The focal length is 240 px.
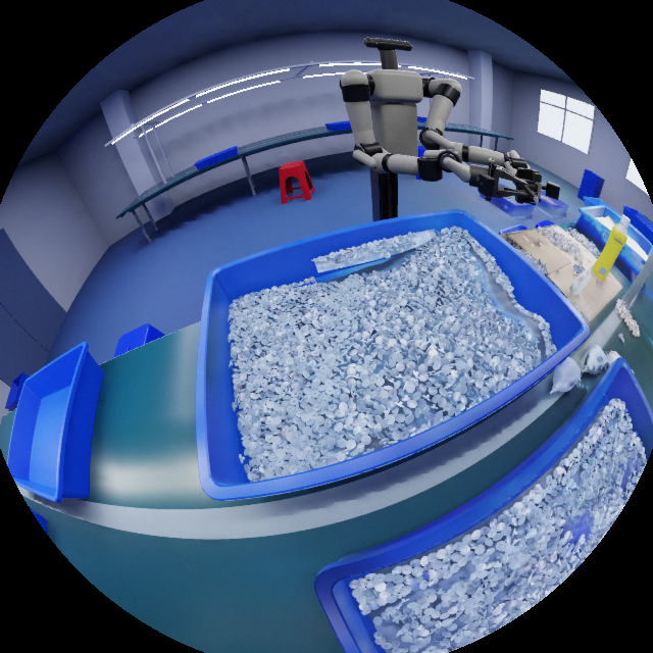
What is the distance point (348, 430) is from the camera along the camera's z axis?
30.1 centimetres

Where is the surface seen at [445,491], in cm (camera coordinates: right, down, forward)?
(16.0, 22.2, 24.2)

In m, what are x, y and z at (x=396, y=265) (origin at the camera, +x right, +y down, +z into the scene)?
(0.155, -0.135, 0.506)

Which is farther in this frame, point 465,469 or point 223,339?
point 223,339

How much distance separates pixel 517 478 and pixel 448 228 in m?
0.534

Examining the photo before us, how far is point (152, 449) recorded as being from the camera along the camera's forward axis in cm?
32.7

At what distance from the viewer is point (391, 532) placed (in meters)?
0.222

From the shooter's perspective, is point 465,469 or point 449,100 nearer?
point 465,469

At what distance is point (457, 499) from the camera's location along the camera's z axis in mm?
230

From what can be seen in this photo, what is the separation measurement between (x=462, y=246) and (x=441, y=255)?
66 mm

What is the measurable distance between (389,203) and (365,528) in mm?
1187

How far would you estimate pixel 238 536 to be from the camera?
0.233m

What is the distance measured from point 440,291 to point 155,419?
60.8cm

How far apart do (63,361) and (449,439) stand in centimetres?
96.5

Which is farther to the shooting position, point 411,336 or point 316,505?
point 411,336

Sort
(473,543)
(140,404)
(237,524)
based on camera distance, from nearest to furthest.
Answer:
(473,543)
(237,524)
(140,404)

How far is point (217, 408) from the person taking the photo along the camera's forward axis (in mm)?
293

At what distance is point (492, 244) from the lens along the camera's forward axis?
1.353ft

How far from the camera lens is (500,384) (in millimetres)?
286

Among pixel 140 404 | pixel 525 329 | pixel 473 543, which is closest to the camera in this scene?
pixel 473 543

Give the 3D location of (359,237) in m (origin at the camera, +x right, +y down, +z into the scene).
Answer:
(0.069, -0.185, 0.472)

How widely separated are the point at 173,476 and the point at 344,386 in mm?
336

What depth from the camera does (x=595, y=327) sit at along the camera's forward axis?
31.9 centimetres
